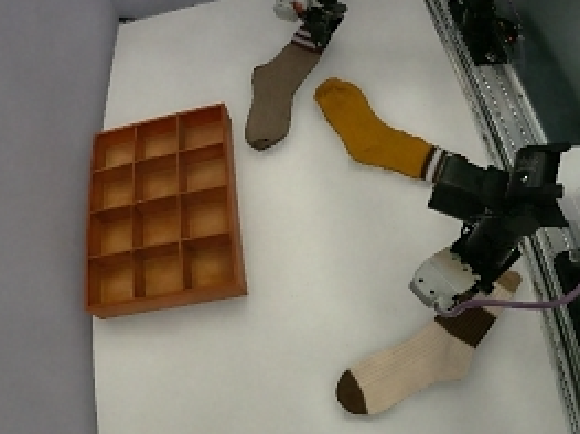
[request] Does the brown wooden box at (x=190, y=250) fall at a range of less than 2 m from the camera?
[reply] Yes.
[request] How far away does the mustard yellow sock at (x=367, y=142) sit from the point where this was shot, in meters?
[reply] Roughly 0.832 m.
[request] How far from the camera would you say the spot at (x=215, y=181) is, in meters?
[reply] Roughly 0.837 m.
